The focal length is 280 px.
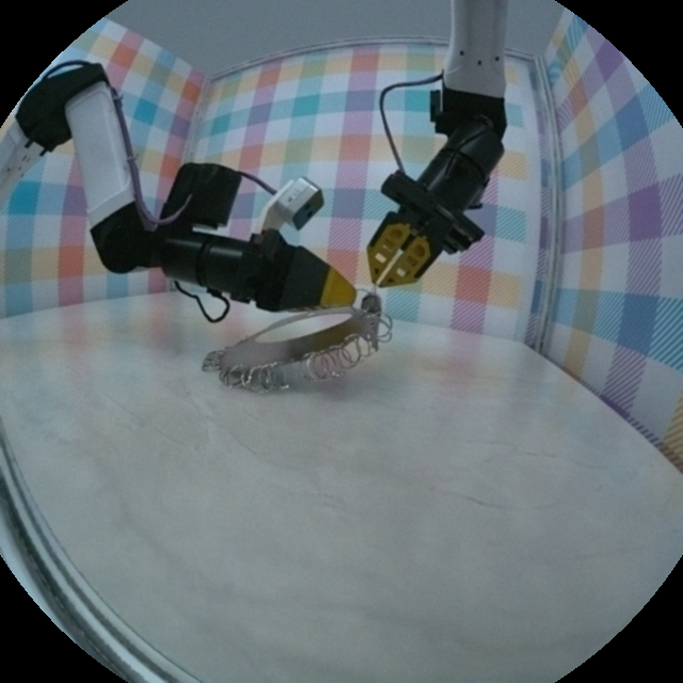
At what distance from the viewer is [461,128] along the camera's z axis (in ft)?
0.661

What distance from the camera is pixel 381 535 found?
0.317 feet

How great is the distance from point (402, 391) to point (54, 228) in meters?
0.908

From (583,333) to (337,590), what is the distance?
613 mm

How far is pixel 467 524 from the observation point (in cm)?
10.0

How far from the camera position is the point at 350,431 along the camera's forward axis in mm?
178

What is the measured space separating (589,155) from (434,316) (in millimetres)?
573

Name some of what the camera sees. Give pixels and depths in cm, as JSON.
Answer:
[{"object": "grey metal plate", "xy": [276, 352], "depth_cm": 23.6}]

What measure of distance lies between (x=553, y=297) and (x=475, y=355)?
0.365 metres

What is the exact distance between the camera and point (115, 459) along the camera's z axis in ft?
0.347

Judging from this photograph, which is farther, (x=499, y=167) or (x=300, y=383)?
(x=499, y=167)

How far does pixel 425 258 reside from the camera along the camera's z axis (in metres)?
0.227

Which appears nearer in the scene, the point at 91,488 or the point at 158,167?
the point at 91,488

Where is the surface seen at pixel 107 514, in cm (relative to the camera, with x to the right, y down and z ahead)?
(-10.1, 7.5, 7.2)

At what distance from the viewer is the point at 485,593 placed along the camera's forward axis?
6.3 cm

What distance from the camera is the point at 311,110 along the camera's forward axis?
644mm

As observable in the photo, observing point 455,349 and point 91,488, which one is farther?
point 455,349

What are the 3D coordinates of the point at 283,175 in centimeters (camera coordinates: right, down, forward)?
(-17.4, -49.7, 71.6)
